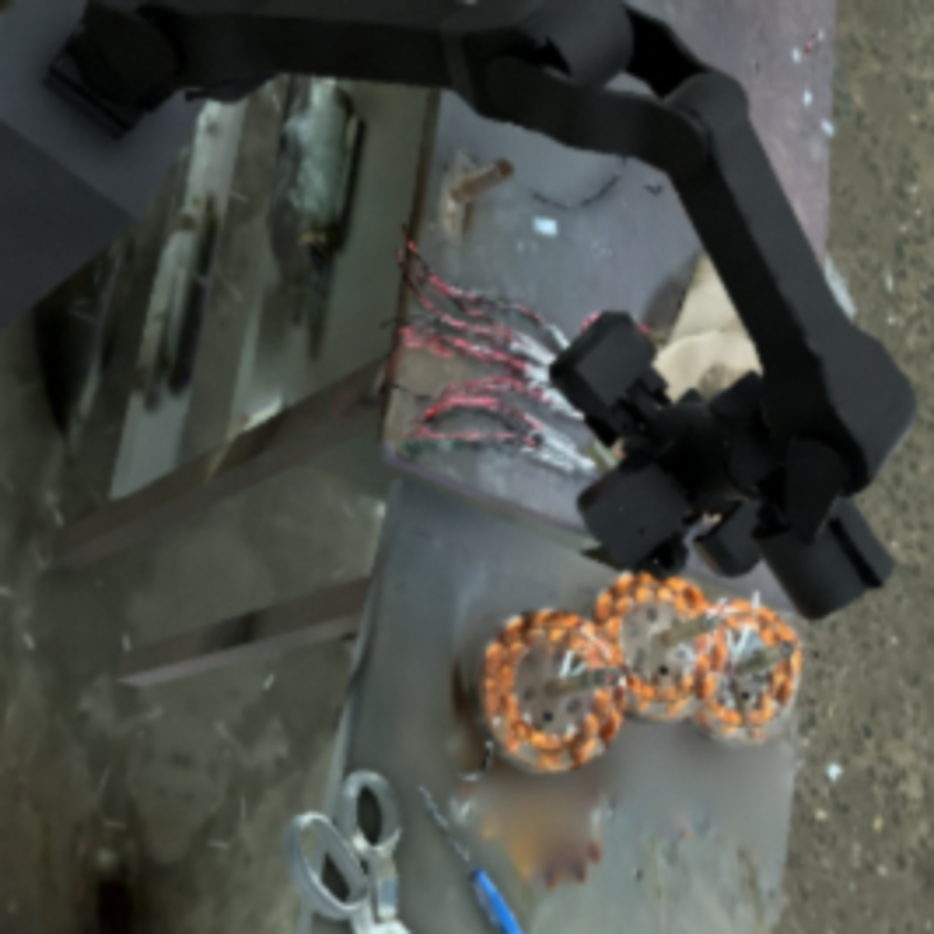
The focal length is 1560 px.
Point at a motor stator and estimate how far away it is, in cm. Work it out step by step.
Location: (547, 662)
Endpoints: (547, 772), (564, 609)
Size in the image = √((564 - 547)² + (772 - 609)²) = 164 px
Real size ≈ 12.3 cm
Distance from the camera = focal length · real size / size in the image = 1560 · 12.3 / 164 = 117.0 cm
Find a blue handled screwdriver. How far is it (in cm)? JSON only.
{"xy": [494, 900], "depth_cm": 112.8}
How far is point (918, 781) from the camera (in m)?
2.839
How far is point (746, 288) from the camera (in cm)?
80.5
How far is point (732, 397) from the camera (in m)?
0.863
